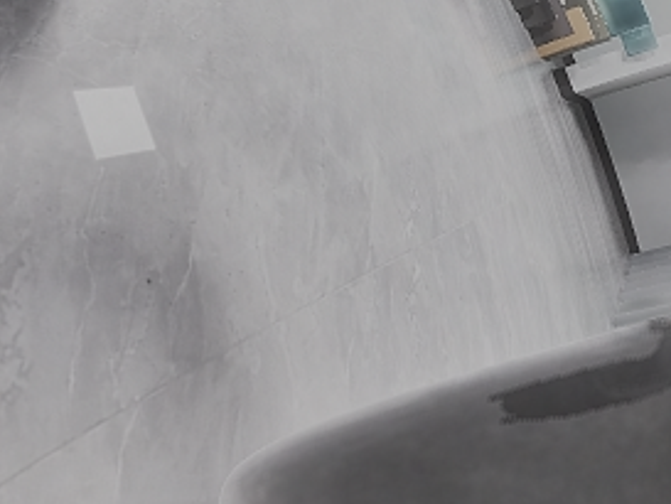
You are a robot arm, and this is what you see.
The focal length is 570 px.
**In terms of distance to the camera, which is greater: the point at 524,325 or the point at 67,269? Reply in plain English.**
The point at 524,325 is the more distant one.

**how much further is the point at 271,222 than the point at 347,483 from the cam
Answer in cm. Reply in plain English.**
Close to 64.9 centimetres.

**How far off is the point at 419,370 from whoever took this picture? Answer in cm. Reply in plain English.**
Depth: 90.4 centimetres.

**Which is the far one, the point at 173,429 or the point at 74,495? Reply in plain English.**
I'd go with the point at 173,429.

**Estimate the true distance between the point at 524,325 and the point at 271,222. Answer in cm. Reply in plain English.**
My estimate is 90.6 centimetres.

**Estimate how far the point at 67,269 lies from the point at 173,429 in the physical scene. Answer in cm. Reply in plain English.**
I get 18.0 centimetres.

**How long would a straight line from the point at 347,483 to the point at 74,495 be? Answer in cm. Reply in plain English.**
About 42.9 centimetres apart.

